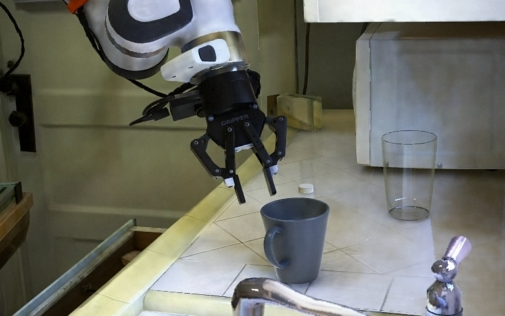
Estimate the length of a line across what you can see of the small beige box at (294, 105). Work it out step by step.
True size ≈ 7.7 cm
Endpoints: (293, 126), (296, 94)
Size in pixels = √((296 − 293)² + (126 − 94)²) = 32 px
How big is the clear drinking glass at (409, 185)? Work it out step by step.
True size ≈ 14.9 cm
Endpoints: (409, 130), (409, 220)
Size in pixels = 220 − 130 = 90 px
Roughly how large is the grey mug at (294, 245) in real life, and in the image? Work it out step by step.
True size ≈ 12.3 cm
Endpoints: (294, 197), (294, 284)
Size in pixels = 284 − 197 = 87 px
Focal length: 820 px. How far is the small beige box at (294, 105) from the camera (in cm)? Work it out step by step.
Depth = focal length × true size ÷ size in pixels = 820 × 7.7 ÷ 32 = 197.3 cm
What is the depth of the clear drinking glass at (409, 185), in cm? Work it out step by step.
Depth = focal length × true size ÷ size in pixels = 820 × 14.9 ÷ 90 = 135.8 cm
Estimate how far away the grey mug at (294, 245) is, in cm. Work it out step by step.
Depth = focal length × true size ÷ size in pixels = 820 × 12.3 ÷ 87 = 115.9 cm
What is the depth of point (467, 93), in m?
1.47
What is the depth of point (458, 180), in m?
1.49
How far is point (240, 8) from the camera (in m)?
2.23
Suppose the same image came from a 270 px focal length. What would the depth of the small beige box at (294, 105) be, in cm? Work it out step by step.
Depth = focal length × true size ÷ size in pixels = 270 × 7.7 ÷ 32 = 65.0 cm
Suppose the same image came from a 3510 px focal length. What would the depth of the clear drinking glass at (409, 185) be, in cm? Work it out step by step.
Depth = focal length × true size ÷ size in pixels = 3510 × 14.9 ÷ 90 = 581.1 cm
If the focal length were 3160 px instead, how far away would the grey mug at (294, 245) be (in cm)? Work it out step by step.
Depth = focal length × true size ÷ size in pixels = 3160 × 12.3 ÷ 87 = 446.8 cm
